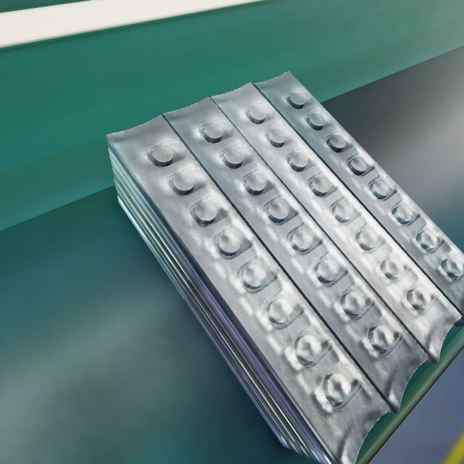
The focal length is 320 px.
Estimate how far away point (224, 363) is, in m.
0.20
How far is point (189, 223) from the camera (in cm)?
15.4
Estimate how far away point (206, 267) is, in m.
0.15
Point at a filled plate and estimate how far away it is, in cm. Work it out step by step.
Location: (288, 226)
Opposite edges: (194, 103), (407, 383)
Size in the image = sqrt((407 - 194)**2 + (383 - 103)**2) = 352 px
Physical size ~ 18.3 cm
Distance from the camera = focal length * physical size / size in the image = 320 * 18.3 / 352 = 16.6 cm
